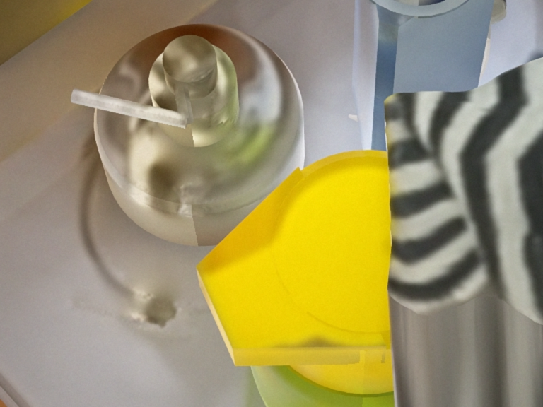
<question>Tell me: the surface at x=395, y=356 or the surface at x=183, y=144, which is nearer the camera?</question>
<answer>the surface at x=395, y=356</answer>
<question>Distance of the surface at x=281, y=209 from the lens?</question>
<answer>0.439m</answer>
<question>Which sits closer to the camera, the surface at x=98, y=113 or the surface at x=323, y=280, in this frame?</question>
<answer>the surface at x=323, y=280</answer>
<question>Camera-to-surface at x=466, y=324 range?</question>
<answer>0.407m</answer>
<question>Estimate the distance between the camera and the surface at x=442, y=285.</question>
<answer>0.407m</answer>
